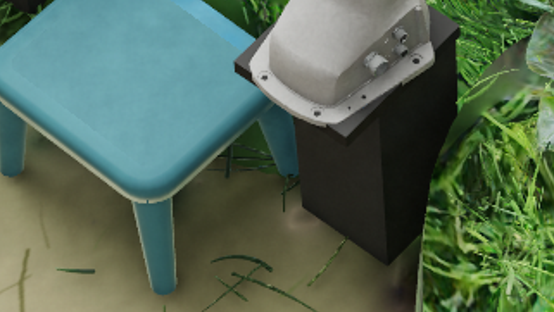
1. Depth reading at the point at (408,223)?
416 cm
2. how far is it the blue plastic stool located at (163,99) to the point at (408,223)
34 cm
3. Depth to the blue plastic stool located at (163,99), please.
408 cm
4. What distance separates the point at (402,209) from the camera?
412 cm
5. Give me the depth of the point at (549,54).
397 cm
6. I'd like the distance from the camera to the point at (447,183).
395 cm
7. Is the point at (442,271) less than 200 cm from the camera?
Nope
